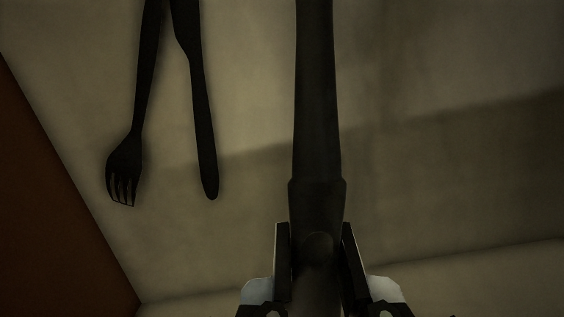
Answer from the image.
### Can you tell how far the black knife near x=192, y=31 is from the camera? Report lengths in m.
0.140

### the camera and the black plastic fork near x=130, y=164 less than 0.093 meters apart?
No

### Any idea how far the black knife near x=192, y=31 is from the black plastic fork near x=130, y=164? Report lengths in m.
0.092

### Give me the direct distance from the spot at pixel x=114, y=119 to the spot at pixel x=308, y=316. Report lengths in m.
0.162

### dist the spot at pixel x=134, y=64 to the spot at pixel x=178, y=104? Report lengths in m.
0.033

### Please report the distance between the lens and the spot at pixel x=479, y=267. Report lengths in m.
0.184

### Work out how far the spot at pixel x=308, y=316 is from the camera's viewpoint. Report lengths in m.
0.119

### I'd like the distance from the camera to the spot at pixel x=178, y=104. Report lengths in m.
0.157

